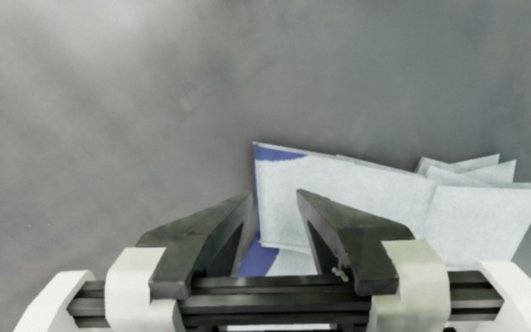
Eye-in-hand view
From fingertips to the surface at (395, 21), what's the distance in centimetres? Roughly is fine. Number only. Answer: 15
in my own camera frame should I move up or down so I'm pointing straight at the surface at (308, 76) Answer: up
How much approach distance remains between the fingertips and the surface at (206, 82) in centimetres? Roughly is fine. Number only. Answer: 5
Before grasping the surface at (206, 82), what lateral and vertical alignment move is needed in centimetres? Roughly is fine. Answer: left: 5 and up: 6
How far in front of the tool tip does the surface at (308, 76) sit along the approach axis, ignoring sideways offset in centimetres? Roughly is fine. Number only. Answer: 6
